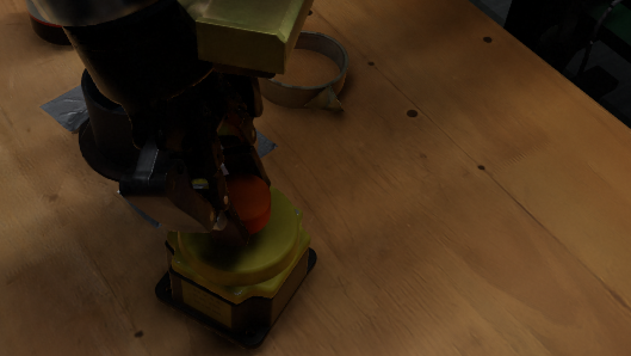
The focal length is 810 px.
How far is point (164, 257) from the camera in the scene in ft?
1.902

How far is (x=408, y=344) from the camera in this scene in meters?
0.549

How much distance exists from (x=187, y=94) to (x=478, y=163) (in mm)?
313

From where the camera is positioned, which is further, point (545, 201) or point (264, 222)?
point (545, 201)

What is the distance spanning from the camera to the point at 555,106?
2.340ft

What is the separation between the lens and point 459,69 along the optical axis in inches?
28.98

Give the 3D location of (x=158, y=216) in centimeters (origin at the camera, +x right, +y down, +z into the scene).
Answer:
(-8.5, 2.1, 43.1)

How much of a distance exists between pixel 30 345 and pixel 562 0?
2.059ft

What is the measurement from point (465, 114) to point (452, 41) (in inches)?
3.81

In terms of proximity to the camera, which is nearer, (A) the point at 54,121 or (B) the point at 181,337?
(B) the point at 181,337

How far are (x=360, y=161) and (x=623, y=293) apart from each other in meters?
0.219

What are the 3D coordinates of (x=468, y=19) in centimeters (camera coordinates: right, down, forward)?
(14.8, -15.3, 78.5)

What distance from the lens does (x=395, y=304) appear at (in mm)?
569

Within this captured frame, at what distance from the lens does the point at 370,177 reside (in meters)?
0.644

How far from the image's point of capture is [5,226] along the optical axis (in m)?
0.587

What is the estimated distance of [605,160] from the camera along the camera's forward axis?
2.216 ft

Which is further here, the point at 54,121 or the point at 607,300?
the point at 54,121
